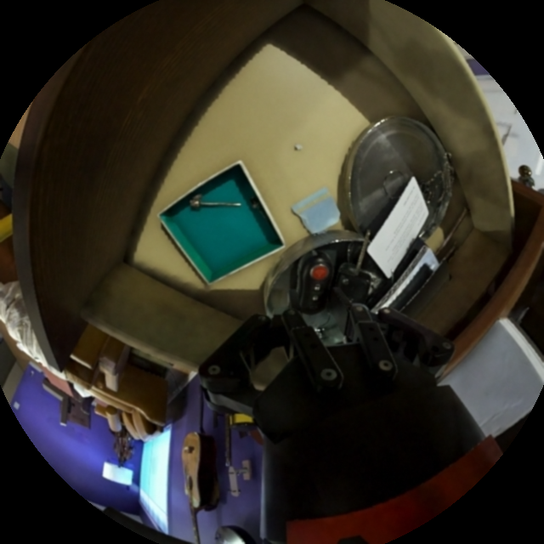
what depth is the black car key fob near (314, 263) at 15.8 centimetres
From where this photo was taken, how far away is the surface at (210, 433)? 104.5 centimetres
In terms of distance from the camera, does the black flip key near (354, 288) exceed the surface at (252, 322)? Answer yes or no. yes
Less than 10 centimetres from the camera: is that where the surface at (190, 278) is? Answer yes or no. no
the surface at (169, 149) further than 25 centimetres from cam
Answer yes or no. no
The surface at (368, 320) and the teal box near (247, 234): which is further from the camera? the teal box near (247, 234)
